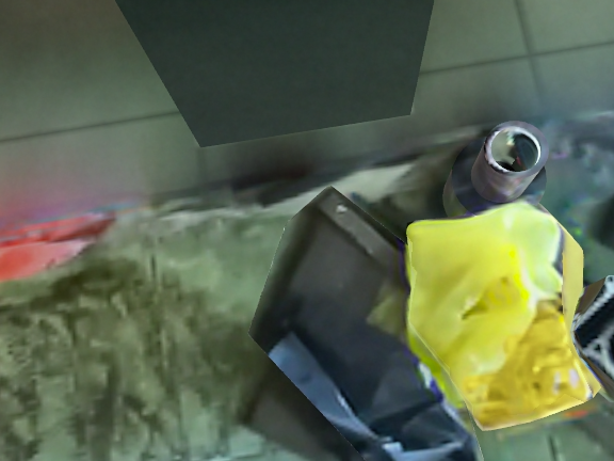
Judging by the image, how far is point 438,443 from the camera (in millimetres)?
636

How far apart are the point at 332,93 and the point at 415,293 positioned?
22.6 centimetres

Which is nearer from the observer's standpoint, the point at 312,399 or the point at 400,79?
the point at 312,399

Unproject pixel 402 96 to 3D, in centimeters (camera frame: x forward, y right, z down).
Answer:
(74.2, 10.4, -14.6)

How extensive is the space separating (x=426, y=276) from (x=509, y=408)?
0.139 m

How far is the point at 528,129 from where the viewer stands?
23.85 inches

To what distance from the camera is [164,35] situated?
22.06 inches

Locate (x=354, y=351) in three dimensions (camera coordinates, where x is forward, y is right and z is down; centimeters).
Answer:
(66.7, 4.7, 11.9)

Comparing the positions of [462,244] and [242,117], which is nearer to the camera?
[462,244]

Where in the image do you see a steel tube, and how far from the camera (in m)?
(514,149), 0.655 m

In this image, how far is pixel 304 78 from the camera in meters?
0.669

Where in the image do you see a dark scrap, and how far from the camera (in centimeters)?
(381, 370), 65.8 centimeters

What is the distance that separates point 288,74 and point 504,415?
378 millimetres

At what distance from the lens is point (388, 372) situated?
65.7 centimetres

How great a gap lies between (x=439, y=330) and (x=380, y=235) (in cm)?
11.7

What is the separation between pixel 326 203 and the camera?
0.715m

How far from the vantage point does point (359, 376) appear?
65.9 cm

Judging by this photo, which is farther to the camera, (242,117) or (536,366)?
(242,117)

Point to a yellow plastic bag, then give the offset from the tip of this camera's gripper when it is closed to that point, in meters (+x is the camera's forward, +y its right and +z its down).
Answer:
(490, 314), offset (0.563, 0.175, 0.083)

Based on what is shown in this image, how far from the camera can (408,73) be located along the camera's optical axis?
2.265ft
